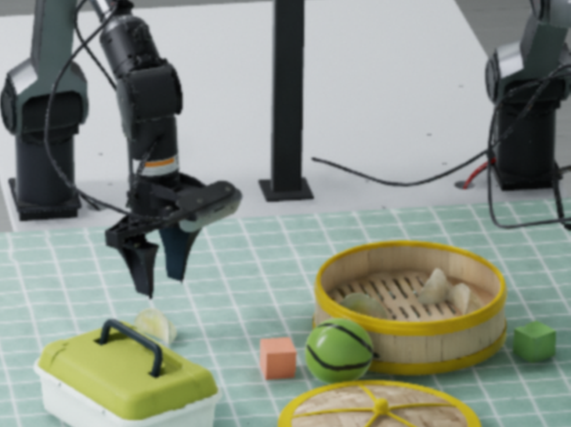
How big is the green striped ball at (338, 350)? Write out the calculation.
Real size: about 7.6 cm
Opposite edges: (313, 376), (362, 327)
Size in the image = sqrt((362 - 313)^2 + (376 - 327)^2) = 69 px
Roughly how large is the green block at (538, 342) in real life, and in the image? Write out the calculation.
Real size: about 4.8 cm
Opposite edges: (512, 342), (555, 342)
Size in the image = 555 - 512 = 43 px
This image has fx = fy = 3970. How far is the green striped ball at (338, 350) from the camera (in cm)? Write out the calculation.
Depth = focal length * real size / size in the image = 3970 * 7.6 / 69 = 437.3 cm
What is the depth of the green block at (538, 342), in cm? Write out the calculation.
Depth = focal length * real size / size in the image = 3970 * 4.8 / 43 = 443.2 cm
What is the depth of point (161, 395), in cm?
422.5
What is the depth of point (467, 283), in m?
4.57
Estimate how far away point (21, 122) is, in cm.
476.7
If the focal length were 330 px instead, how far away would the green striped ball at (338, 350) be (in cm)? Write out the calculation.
Depth = focal length * real size / size in the image = 330 * 7.6 / 69 = 36.3 cm
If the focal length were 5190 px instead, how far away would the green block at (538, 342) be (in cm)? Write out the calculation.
Depth = focal length * real size / size in the image = 5190 * 4.8 / 43 = 579.3 cm
